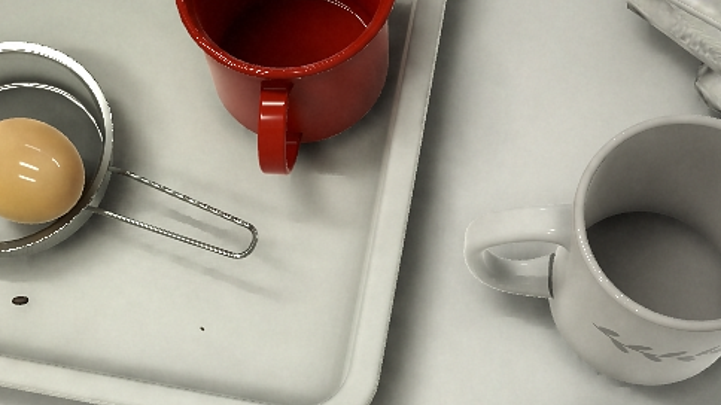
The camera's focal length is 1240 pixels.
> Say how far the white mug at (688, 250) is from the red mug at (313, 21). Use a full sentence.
The vector from the white mug at (688, 250) to the red mug at (313, 21) has a length of 19.8 cm.
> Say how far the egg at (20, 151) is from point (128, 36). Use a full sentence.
The vector from the egg at (20, 151) to point (128, 36) has a length of 10.0 cm.
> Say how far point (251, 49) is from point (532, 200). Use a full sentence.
The vector from point (251, 49) to point (532, 200) has a length of 14.7 cm.
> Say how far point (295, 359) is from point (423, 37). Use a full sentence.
The vector from point (295, 359) to point (423, 37) has a length of 15.2 cm.
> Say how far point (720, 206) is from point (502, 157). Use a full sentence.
The vector from point (720, 206) to point (502, 157) has a length of 9.9 cm.
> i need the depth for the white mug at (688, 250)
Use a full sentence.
The white mug at (688, 250) is at a depth of 54.1 cm.
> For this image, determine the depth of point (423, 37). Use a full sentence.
Point (423, 37) is at a depth of 55.3 cm.
